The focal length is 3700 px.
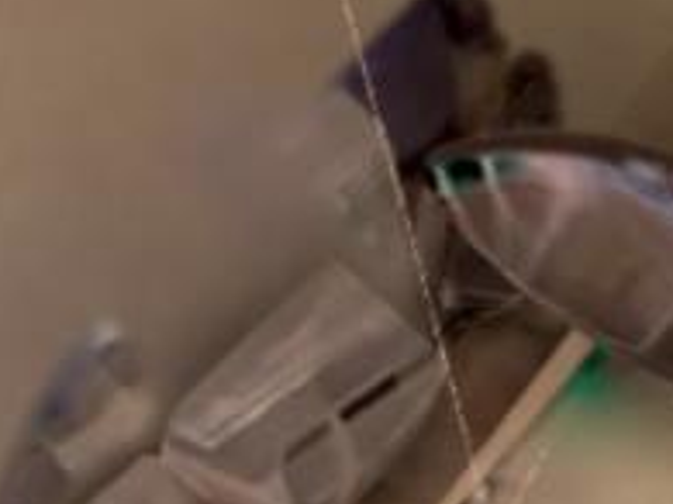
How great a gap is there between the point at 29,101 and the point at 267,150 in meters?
0.066

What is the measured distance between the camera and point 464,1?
1038 millimetres

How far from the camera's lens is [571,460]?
0.726 metres

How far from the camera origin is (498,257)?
0.711 meters

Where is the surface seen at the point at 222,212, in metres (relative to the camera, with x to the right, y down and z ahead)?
(-0.031, -0.011, 0.993)

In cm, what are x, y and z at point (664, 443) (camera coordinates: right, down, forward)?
(6.4, 3.7, 73.1)

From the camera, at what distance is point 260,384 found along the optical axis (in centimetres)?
93.3

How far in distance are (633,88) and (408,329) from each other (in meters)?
0.125

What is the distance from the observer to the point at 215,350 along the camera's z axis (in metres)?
0.973

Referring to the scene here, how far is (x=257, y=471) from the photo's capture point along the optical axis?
0.922 meters

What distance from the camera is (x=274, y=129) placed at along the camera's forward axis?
100.8 cm

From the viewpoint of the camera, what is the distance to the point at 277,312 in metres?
0.944
